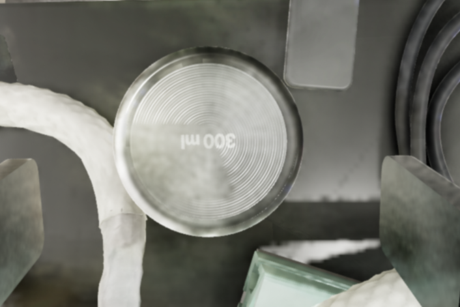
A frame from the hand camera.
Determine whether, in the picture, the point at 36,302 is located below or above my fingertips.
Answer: Below.
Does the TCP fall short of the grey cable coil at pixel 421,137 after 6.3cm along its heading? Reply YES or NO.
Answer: YES.
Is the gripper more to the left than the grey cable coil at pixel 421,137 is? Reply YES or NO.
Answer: YES.
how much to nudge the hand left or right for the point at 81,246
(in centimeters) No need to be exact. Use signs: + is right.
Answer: -6
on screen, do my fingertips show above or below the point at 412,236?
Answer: Above.
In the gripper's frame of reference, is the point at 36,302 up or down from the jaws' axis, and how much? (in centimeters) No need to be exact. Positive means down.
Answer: 8
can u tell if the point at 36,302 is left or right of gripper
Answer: left
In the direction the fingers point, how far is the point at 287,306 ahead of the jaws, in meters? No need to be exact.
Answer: 0.03
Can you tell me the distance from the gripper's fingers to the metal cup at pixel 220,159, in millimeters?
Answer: 28
